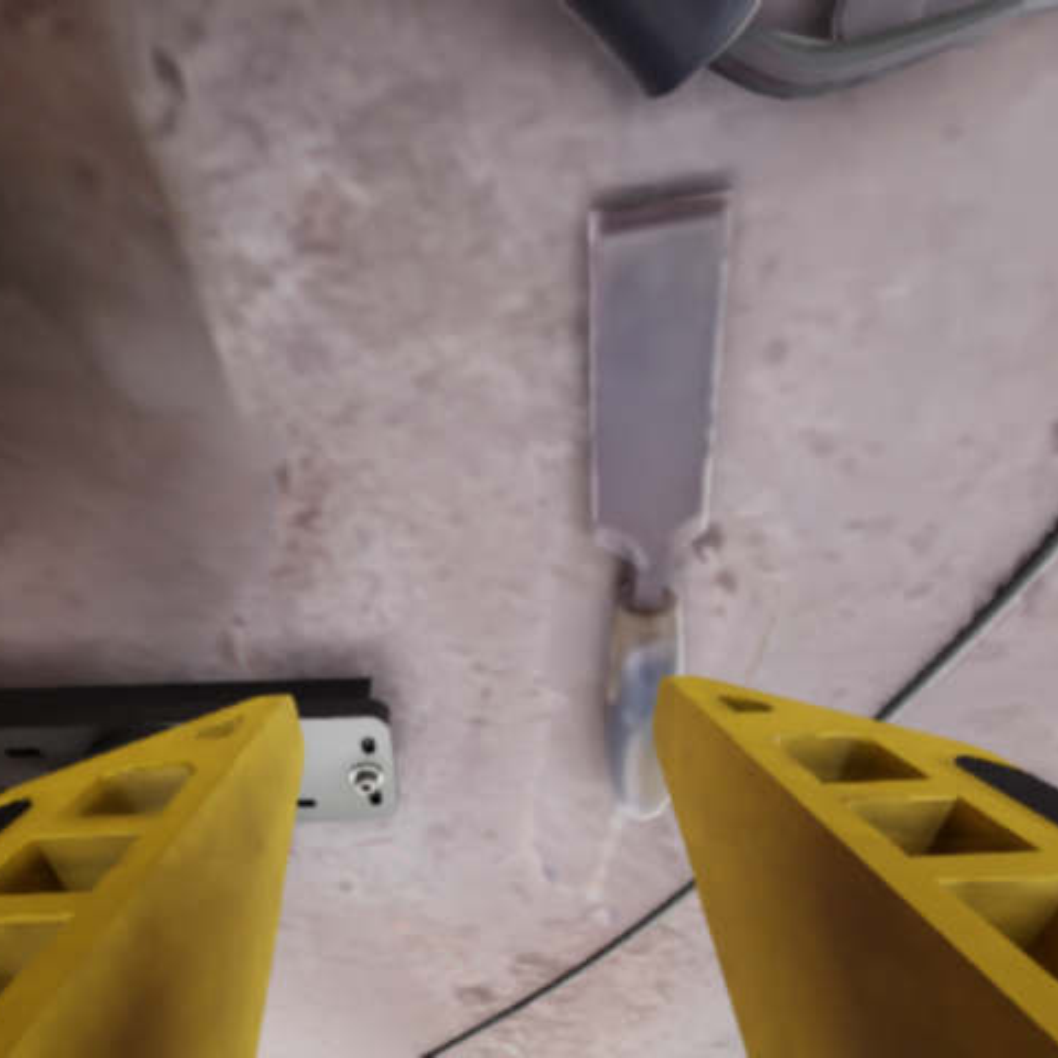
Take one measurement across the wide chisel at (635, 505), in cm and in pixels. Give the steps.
Real size ≈ 4.1 cm
Edges: (593, 505), (707, 505)
Apparent size = 707 − 593 = 114 px
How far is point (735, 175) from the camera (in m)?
0.170
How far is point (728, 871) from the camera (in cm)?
7.3
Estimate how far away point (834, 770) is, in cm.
7.2
